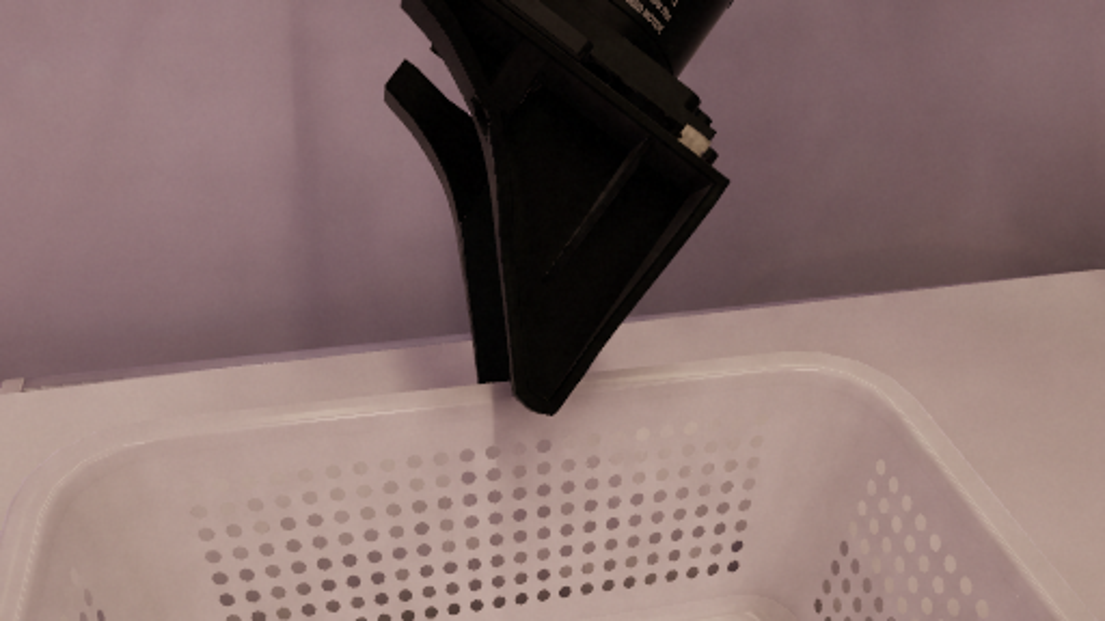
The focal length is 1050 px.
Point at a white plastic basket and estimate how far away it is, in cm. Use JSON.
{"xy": [825, 443], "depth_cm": 35.1}
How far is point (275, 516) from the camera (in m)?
0.321
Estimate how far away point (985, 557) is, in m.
0.288
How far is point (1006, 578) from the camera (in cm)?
28.0
